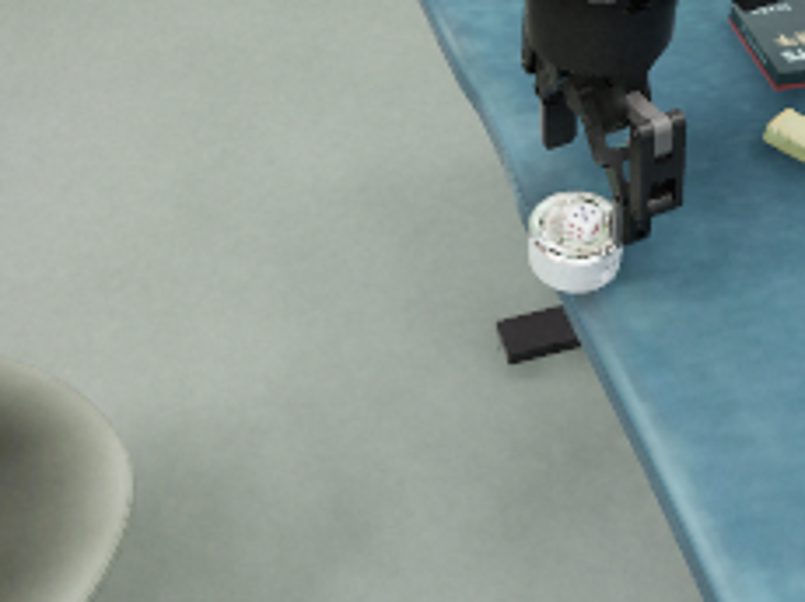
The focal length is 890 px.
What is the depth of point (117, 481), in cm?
80.3
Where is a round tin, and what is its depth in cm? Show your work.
Position in the image: (610, 264)
Endpoints: (532, 263), (615, 273)
Span in pixels = √((615 - 532)² + (273 - 263)²) = 84 px
Real span ≈ 5.1 cm
Distance = focal length · real span / span in pixels = 890 · 5.1 / 84 = 54.0 cm
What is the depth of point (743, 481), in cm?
47.0
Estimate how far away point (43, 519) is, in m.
0.78
